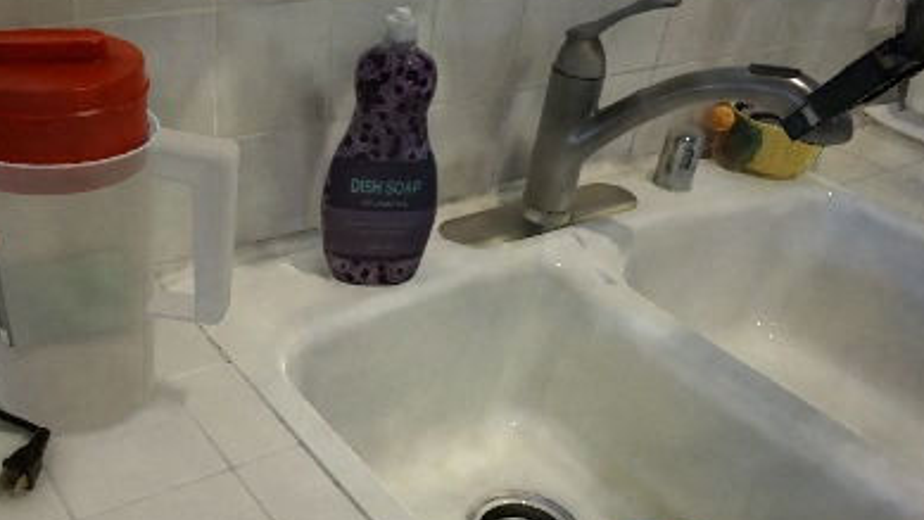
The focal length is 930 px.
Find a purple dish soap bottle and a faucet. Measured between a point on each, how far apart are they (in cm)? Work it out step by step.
Purple dish soap bottle: at (388, 134), depth ≈ 76.2 cm
Faucet: at (782, 91), depth ≈ 79.4 cm
Offset across the image ≈ 34.2 cm
Depth offset = 79.4 − 76.2 = 3.2 cm
Straight-line distance = √(offset across the image² + depth offset²) = √(34.2² + 3.2²) = 34.3 cm
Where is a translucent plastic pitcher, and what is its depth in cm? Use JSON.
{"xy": [98, 250], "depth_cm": 57.6}
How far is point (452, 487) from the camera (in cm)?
93.9
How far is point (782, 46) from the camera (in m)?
1.159
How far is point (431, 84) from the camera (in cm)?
74.4
